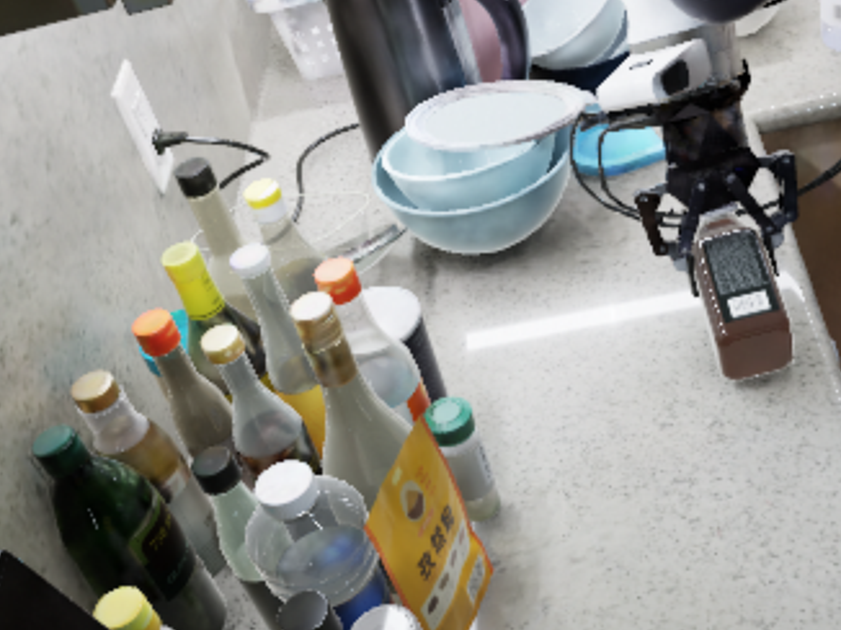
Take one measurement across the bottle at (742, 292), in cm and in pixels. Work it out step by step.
True size ≈ 6.4 cm
Edges: (702, 304), (776, 284)
Size in pixels = √((776 − 702)² + (304 − 284)²) = 77 px
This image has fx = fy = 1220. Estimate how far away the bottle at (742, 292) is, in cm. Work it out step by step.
Depth = focal length × true size / size in pixels = 1220 × 6.4 / 77 = 101.4 cm
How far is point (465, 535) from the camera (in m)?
0.95
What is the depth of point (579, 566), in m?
0.97
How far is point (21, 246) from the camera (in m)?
0.92
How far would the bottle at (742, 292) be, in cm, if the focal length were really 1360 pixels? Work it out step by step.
Depth = focal length × true size / size in pixels = 1360 × 6.4 / 77 = 113.0 cm
